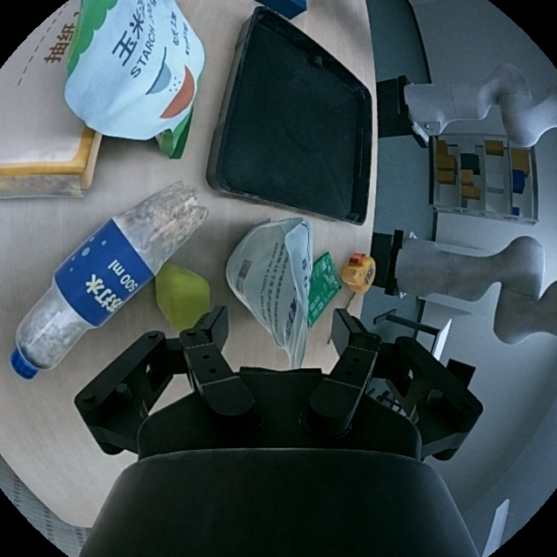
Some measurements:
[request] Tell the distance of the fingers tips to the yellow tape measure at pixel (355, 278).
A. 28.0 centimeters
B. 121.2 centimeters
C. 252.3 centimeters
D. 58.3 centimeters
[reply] A. 28.0 centimeters
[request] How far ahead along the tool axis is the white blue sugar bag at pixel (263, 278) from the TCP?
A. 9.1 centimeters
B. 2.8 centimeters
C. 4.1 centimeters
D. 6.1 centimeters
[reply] D. 6.1 centimeters
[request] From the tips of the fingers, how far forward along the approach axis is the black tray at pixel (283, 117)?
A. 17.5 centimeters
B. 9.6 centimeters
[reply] A. 17.5 centimeters
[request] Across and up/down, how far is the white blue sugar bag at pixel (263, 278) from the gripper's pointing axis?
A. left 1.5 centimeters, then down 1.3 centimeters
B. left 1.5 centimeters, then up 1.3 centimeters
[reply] B. left 1.5 centimeters, then up 1.3 centimeters
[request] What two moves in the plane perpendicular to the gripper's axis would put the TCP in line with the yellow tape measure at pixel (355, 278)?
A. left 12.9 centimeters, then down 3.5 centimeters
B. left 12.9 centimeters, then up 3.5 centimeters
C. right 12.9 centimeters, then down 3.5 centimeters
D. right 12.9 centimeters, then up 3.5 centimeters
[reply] C. right 12.9 centimeters, then down 3.5 centimeters
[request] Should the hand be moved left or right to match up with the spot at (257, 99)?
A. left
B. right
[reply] A. left
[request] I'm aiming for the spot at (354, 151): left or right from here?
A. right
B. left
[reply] A. right
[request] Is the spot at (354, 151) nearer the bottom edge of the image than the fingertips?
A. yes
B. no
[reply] B. no
